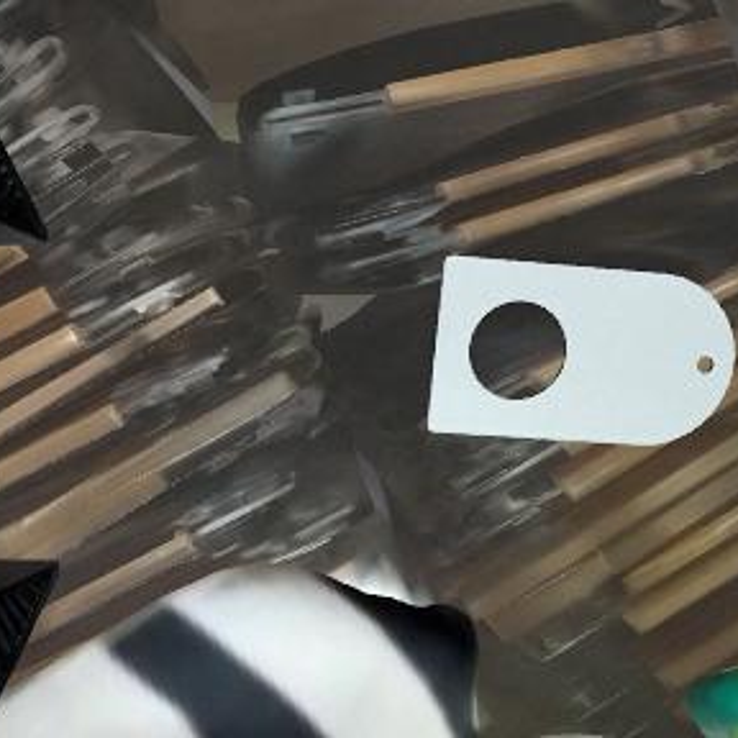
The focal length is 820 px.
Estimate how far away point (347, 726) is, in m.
0.202
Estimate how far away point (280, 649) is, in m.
0.202
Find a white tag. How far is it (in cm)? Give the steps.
Position in the image: (631, 352)
Edge pixels: (436, 343), (732, 368)
Apparent size = sqrt((732 - 436)^2 + (368 - 343)^2) = 297 px
True size: about 8.8 cm
Depth = focal length * true size / apparent size = 820 * 8.8 / 297 = 24.3 cm
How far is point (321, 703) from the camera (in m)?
0.202
